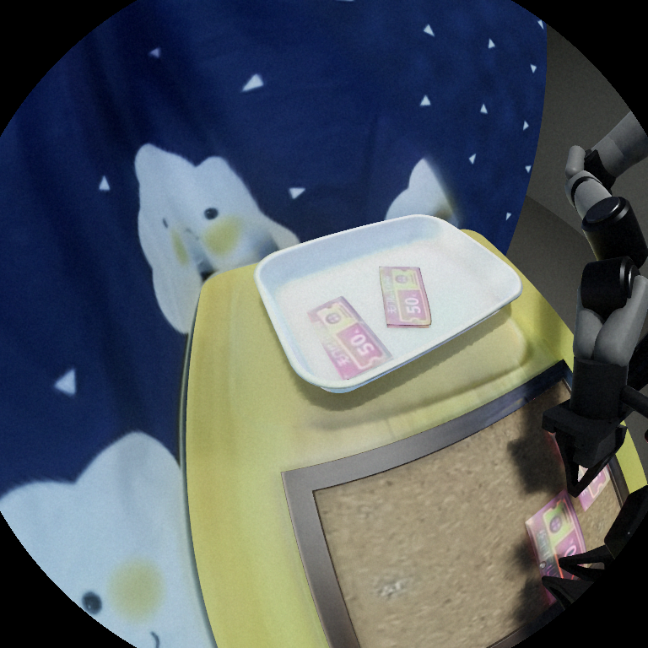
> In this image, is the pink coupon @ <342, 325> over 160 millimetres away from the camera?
Yes.
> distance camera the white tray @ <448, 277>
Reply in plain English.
It's roughly 400 millimetres from the lens.
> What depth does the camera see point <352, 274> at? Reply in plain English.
Its depth is about 421 millimetres.
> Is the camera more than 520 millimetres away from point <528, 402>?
No.
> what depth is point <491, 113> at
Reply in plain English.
Estimated at 315 millimetres.
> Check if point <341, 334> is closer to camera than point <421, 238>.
Yes.
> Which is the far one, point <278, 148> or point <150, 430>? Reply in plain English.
Point <278, 148> sits farther back.
